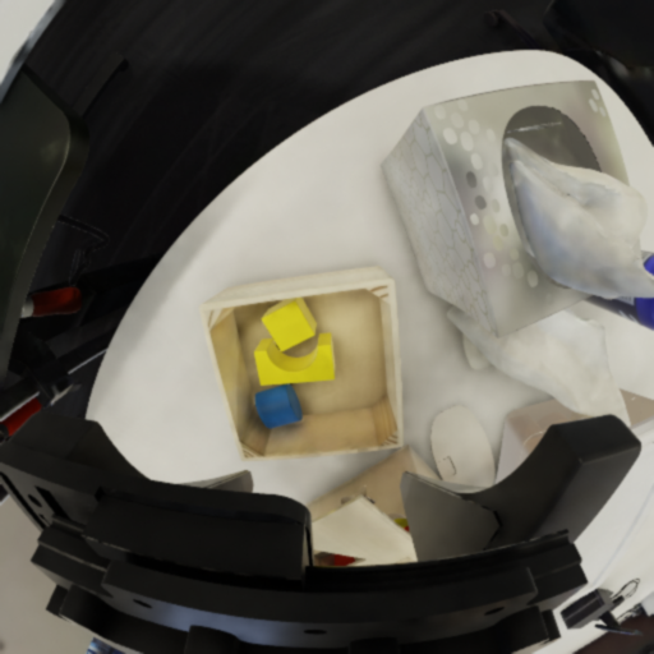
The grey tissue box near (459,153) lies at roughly 12 centimeters from the camera.
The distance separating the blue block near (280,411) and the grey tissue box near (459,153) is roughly 23 centimeters.
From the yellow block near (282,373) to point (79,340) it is 129 centimeters.
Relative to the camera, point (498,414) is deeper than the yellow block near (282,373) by 5 centimeters.
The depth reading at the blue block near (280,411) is 27 centimeters.
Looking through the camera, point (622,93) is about 34 centimeters away.
